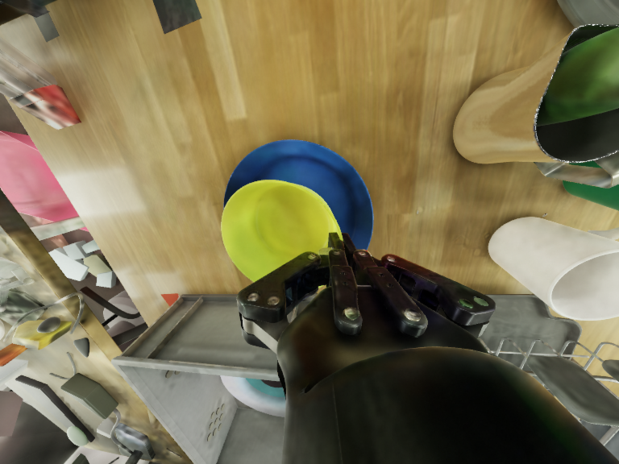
Along the viewing direction, how far away is the spot at pixel column 478, row 89?
1. 8.9 cm
2. 16.5 cm
2

Quick one: depth of the white cup at column 568, row 263?
1. 26.0 cm
2. 45.8 cm
3. 14.8 cm
3

Along the viewing direction, how far away is the spot at pixel column 280, row 10?
1. 10.9 cm
2. 43.3 cm
3. 27.3 cm
4. 17.3 cm
4

Report the depth value at the spot at pixel column 217, row 429.
1. 20.0 cm
2. 41.3 cm
3. 85.3 cm
2

how far away is the spot at pixel column 280, row 10 from the white cup at column 568, row 263
1. 33.1 cm
2. 21.1 cm
3. 52.1 cm
1

How far back from the lens is the spot at pixel column 198, row 14?
1. 9.4 cm
2. 4.9 cm
3. 18.2 cm
4. 2.5 cm
3

Of the spot at pixel column 408, row 31 and the spot at pixel column 573, row 463, which one is farther from the camera?
1. the spot at pixel column 408, row 31
2. the spot at pixel column 573, row 463
1

